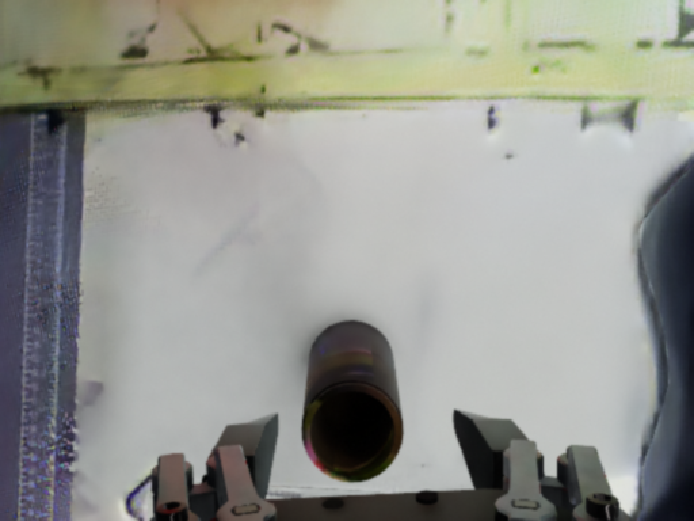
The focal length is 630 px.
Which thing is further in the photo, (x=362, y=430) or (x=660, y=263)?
(x=660, y=263)

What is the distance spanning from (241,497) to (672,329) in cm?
39.7

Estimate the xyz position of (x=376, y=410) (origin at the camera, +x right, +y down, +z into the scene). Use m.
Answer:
(0.016, 0.081, 0.339)

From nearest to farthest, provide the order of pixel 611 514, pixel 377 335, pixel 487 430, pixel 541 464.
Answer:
pixel 611 514 → pixel 541 464 → pixel 487 430 → pixel 377 335

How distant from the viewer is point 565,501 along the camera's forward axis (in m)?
0.154

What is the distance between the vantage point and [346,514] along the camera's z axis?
12.8 cm

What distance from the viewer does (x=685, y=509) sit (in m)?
0.427

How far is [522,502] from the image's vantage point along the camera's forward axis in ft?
0.384

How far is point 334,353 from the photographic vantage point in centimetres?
34.5

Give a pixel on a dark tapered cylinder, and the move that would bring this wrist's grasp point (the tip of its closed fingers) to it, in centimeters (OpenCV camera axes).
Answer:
(350, 373), offset (-0.5, -0.4, 6.5)

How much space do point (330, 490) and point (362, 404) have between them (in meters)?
0.135

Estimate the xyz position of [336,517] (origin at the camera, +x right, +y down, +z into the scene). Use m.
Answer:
(-0.002, 0.052, 0.127)

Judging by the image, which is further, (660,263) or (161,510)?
(660,263)

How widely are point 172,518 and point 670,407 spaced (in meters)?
0.418

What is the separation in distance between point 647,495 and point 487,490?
36.8cm

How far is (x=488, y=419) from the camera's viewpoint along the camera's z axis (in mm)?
192

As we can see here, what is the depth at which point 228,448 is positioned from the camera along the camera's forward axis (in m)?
0.149

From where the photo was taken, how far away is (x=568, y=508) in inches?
6.04
